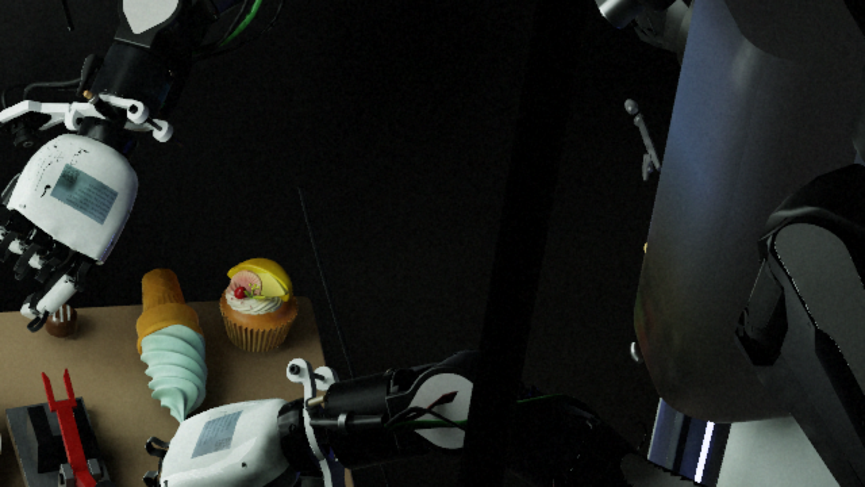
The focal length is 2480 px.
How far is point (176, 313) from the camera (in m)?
2.068
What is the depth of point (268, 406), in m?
1.618
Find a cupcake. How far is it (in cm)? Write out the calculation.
Location: (257, 288)
Edges: (244, 261), (272, 350)
Size in pixels = sqrt((272 - 244)^2 + (350 - 261)^2) = 93 px
Actual size ≈ 8.1 cm
Depth = focal length * actual size / size in pixels = 2480 * 8.1 / 93 = 216.0 cm
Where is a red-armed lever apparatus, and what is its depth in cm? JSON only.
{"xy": [58, 428], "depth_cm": 200.8}
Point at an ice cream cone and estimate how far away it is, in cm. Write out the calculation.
Location: (164, 346)
Edges: (139, 354), (204, 335)
Size in pixels = sqrt((204 - 139)^2 + (354 - 335)^2) = 68 px
Actual size ≈ 5.6 cm
Depth = focal length * actual size / size in pixels = 2480 * 5.6 / 68 = 204.2 cm
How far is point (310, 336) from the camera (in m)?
2.142
